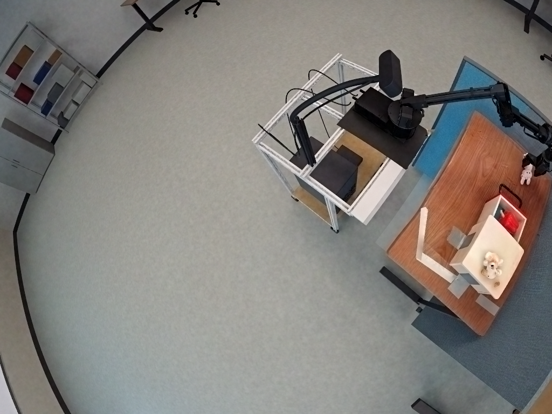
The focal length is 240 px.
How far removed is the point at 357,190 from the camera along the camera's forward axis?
3.886ft

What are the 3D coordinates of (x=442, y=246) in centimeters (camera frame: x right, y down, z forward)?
(44.4, 10.6, 53.2)

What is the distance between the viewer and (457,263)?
46.5 centimetres

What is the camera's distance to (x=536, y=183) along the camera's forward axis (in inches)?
18.07

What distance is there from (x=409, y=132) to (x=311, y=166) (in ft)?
1.00

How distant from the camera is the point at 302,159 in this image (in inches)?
38.66

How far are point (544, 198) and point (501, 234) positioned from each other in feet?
1.17

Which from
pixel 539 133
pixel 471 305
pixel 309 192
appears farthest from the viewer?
pixel 309 192

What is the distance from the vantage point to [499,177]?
513mm

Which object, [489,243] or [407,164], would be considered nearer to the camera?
[489,243]

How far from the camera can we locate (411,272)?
1.779ft

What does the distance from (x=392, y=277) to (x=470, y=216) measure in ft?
2.33

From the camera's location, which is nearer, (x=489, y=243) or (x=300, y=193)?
(x=489, y=243)

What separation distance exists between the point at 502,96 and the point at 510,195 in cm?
35.1

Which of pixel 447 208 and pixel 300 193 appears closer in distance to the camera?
pixel 447 208

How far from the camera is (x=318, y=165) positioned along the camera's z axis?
0.95 metres

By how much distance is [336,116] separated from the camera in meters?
0.74

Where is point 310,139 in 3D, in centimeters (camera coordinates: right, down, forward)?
(14.8, -28.6, 99.5)

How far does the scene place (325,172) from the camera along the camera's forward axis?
3.082 feet

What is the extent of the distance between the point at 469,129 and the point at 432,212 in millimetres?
333

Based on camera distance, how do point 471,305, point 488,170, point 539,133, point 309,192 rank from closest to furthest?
point 539,133, point 471,305, point 488,170, point 309,192

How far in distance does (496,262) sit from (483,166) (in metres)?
0.33

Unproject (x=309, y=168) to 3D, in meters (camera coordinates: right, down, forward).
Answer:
(0.097, -0.113, 0.697)
